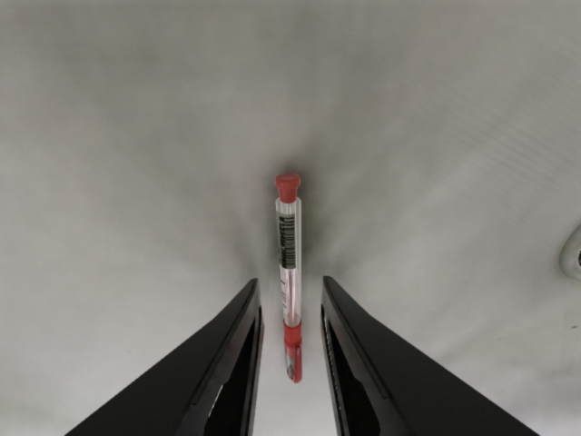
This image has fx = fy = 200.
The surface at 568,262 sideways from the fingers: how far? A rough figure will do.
Something like 14 cm to the right.

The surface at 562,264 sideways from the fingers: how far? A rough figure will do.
Something like 13 cm to the right.

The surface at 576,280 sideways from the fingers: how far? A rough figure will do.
Something like 15 cm to the right.

